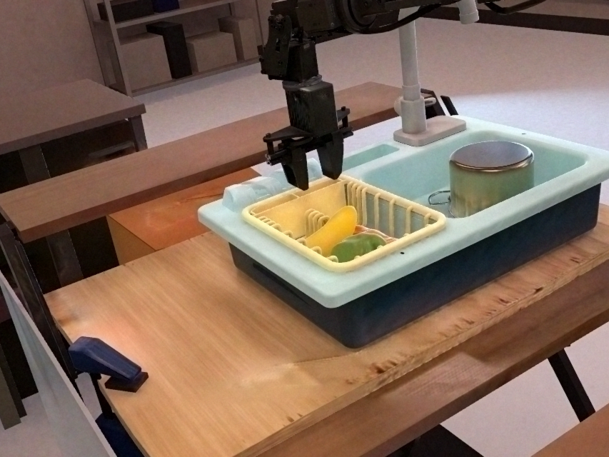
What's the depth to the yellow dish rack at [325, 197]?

783 mm.

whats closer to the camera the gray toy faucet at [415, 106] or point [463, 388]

Point [463, 388].

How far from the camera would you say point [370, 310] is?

643 mm.

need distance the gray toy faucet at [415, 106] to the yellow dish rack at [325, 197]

184 mm.

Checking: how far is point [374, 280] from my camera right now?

610 mm.

